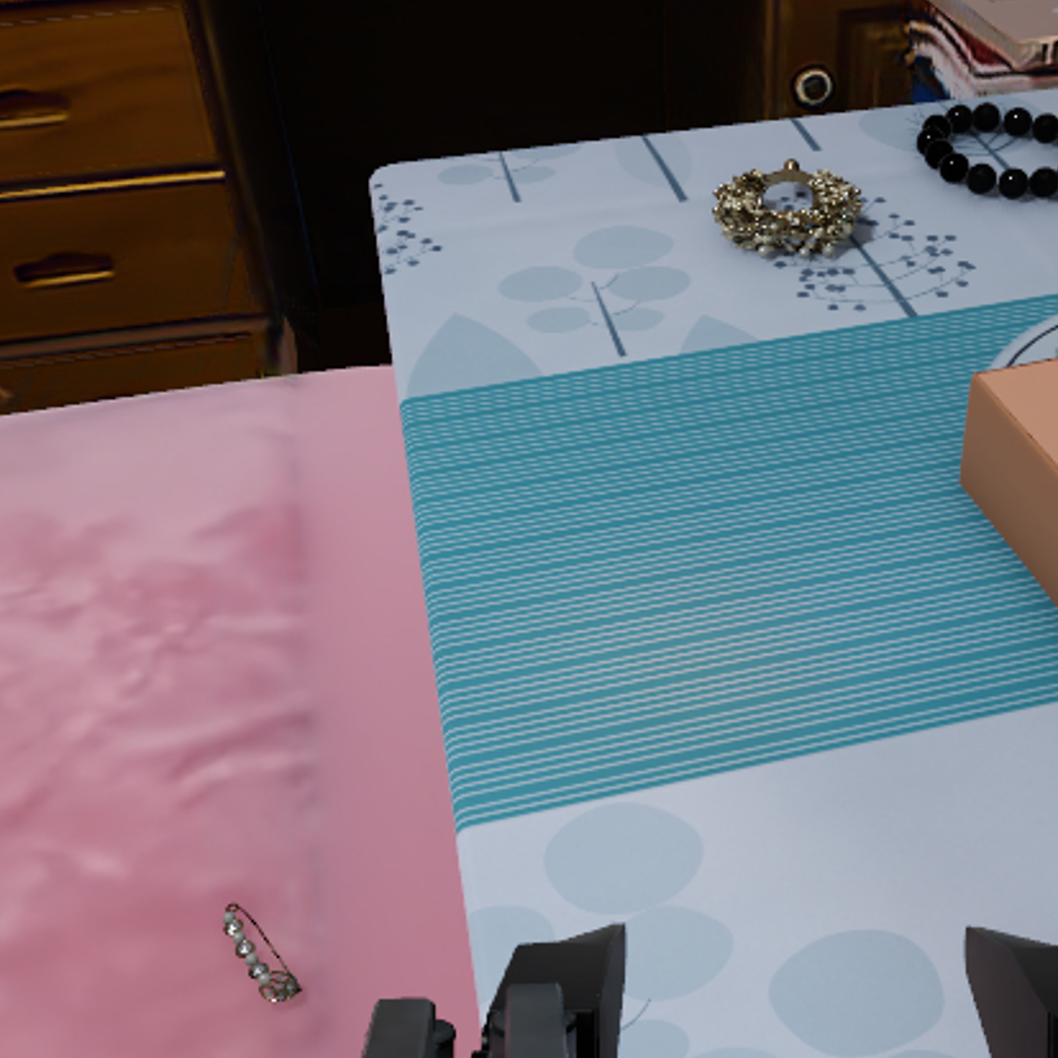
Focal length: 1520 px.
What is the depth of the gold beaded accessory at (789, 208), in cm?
70.9
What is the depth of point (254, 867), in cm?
61.5
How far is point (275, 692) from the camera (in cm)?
68.5
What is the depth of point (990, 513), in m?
0.563
